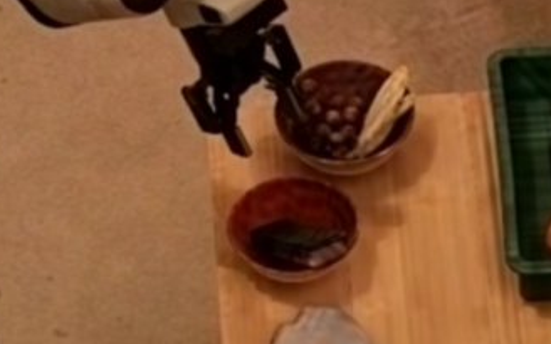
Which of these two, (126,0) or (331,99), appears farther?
(331,99)

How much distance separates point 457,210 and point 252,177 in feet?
0.786

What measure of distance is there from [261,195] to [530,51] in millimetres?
359

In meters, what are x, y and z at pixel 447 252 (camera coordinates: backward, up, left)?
(-4.500, -0.090, -0.193)

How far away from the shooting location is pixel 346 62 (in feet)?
15.134

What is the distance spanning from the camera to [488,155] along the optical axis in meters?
4.595

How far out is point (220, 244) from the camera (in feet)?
14.833

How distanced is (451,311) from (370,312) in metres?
0.089

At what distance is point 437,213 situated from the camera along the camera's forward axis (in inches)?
178.68

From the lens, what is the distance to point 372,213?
454.2 cm

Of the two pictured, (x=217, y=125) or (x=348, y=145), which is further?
(x=348, y=145)

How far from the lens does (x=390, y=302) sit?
4.454 metres

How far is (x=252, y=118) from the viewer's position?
15.247ft

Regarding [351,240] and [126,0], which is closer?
[126,0]

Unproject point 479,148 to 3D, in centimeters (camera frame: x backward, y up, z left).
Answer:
(-460.2, 2.7, -23.4)

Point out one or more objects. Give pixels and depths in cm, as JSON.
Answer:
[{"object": "grapes", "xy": [331, 148], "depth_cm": 457.0}]

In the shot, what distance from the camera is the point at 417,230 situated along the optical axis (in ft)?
14.839

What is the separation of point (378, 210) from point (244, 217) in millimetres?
160
